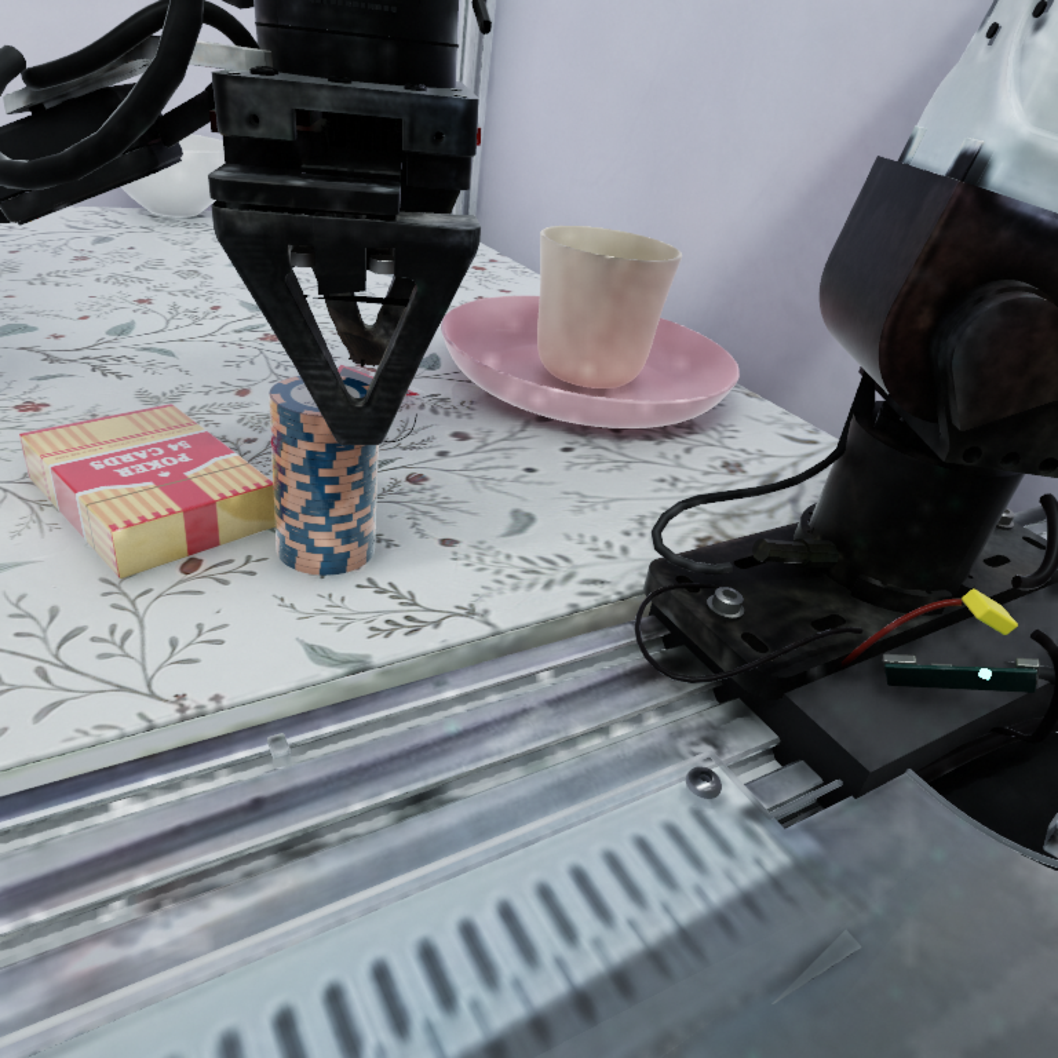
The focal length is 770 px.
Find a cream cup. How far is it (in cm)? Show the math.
Position in the image: (601, 328)
Opposite edges: (538, 305), (662, 309)
Apparent size = √((662 − 538)² + (309 − 305)²) = 124 px
Actual size ≈ 7.8 cm
Depth = focal length × actual size / apparent size = 770 × 7.8 / 124 = 48.4 cm
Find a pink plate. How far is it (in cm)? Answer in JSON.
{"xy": [475, 339], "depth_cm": 53.8}
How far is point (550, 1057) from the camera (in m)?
0.164
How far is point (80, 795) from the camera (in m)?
0.206
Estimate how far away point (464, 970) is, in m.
0.177
